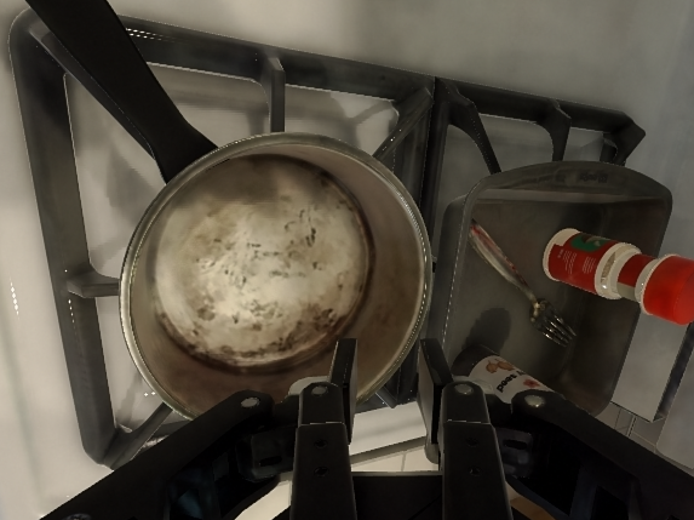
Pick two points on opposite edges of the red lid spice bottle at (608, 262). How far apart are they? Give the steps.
Actual size ≈ 4.2 cm
Opposite edges: (597, 294), (617, 241)
Size in the image = √((617 - 597)² + (294 - 241)²) = 57 px
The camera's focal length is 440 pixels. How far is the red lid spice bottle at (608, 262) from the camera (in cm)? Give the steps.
Depth = focal length · actual size / size in the image = 440 · 4.2 / 57 = 32.4 cm
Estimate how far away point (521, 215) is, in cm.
34.7
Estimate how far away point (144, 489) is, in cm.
8.7
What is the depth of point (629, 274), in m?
0.315
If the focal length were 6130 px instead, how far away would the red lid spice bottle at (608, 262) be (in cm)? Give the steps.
Depth = focal length · actual size / size in the image = 6130 · 4.2 / 57 = 451.7 cm
